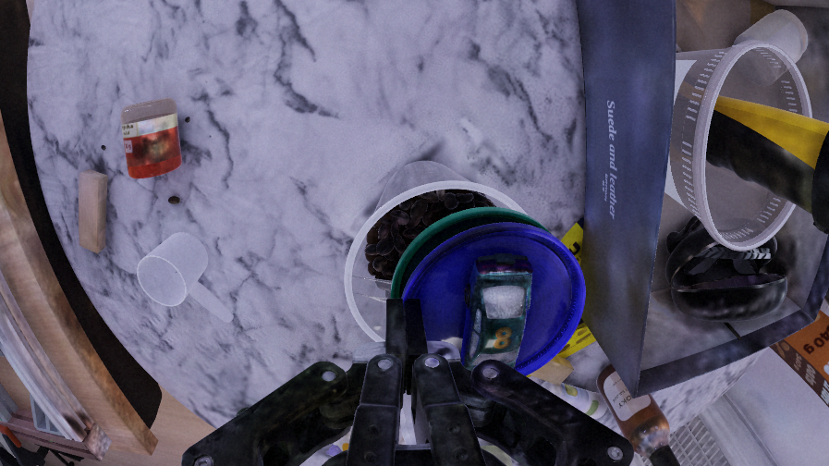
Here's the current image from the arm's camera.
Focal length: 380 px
1. remaining TCP advance to the black case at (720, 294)? A rough figure will do.
5 cm
2. What forward distance along the approach axis separates the fingertips from the translucent plastic scoop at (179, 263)? A rough figure will do.
10 cm
3. Would lining up on the black case mean heading right? Return a boolean.
true
4. what's the side-to-side gap from the fingers to the translucent plastic scoop
A rough figure will do.
left: 17 cm
